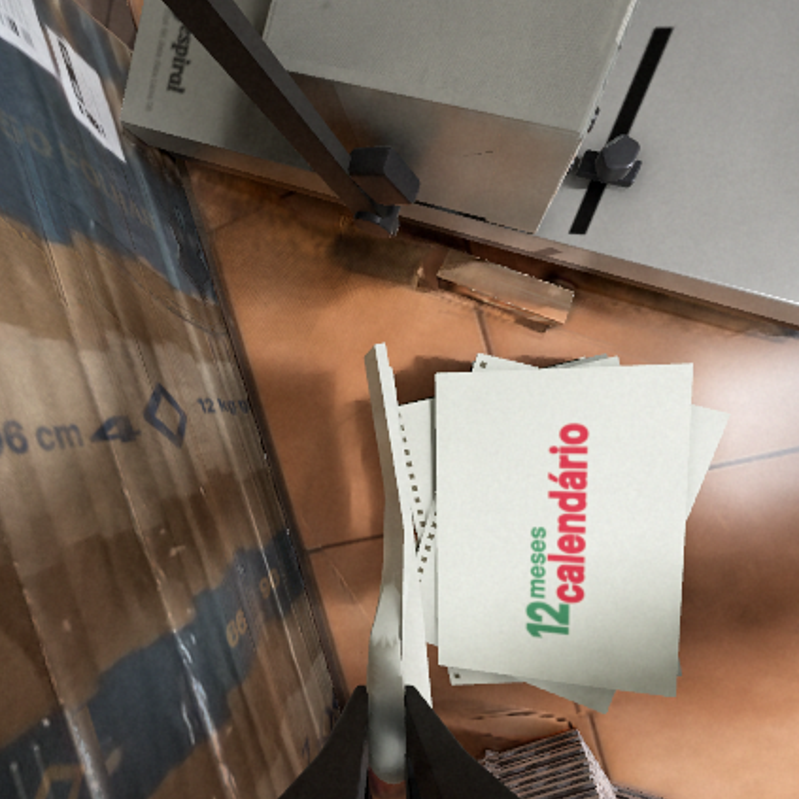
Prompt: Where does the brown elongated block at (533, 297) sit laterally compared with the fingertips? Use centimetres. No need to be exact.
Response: right: 11

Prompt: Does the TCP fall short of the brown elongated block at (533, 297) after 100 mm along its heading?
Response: yes

